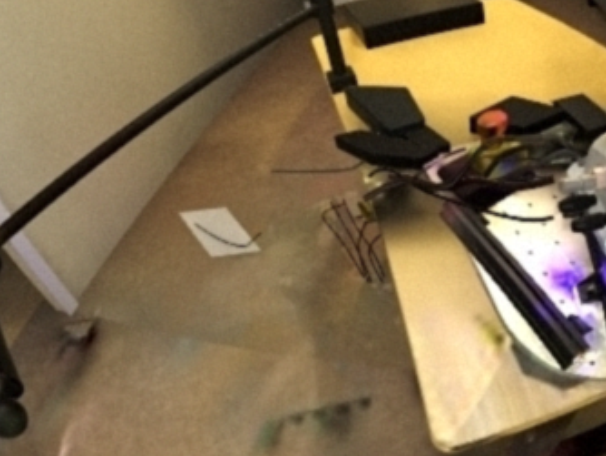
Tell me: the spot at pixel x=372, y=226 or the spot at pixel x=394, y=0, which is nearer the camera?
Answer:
The spot at pixel x=394, y=0
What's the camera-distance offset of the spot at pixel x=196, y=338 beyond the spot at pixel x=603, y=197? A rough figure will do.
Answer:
1.1 metres
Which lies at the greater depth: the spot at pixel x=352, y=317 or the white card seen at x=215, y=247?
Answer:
The white card seen at x=215, y=247
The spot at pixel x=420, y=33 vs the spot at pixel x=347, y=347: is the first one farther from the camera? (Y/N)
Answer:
N
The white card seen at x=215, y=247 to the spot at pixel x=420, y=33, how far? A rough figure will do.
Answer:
1.2 metres
